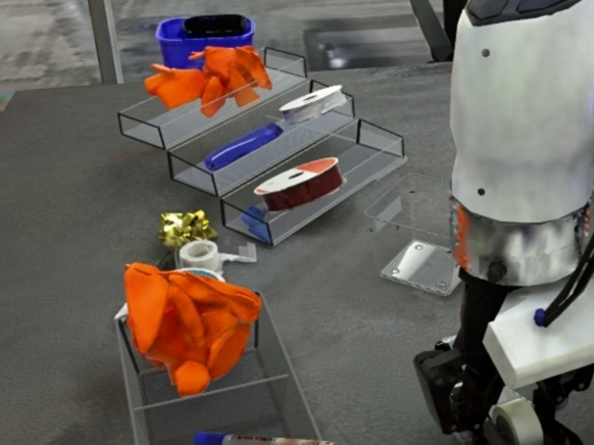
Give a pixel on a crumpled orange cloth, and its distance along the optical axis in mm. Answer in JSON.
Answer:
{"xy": [188, 332], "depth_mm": 815}

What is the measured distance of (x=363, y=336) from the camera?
89.5cm

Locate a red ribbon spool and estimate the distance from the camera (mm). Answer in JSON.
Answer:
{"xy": [277, 190], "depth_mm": 1034}

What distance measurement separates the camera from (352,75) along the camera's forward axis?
1444 mm

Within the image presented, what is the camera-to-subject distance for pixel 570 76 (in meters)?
0.512

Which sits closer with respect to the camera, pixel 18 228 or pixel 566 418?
pixel 566 418

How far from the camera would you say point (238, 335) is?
32.97 inches

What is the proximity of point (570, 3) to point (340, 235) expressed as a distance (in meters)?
0.575

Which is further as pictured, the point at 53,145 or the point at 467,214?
the point at 53,145

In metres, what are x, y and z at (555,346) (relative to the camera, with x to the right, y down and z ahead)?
(0.147, 0.071, 0.537)

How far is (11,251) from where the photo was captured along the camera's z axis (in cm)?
106.4

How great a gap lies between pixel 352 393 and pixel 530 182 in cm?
34.1

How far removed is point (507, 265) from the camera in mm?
576

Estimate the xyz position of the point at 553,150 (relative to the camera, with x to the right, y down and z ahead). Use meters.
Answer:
(0.144, -0.040, 0.531)

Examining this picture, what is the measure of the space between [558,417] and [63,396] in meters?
0.424

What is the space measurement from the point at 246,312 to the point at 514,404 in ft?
0.841

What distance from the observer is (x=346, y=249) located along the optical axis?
1027 millimetres

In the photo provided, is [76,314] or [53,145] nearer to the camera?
[76,314]

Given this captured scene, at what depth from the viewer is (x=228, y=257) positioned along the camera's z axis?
3.354 feet
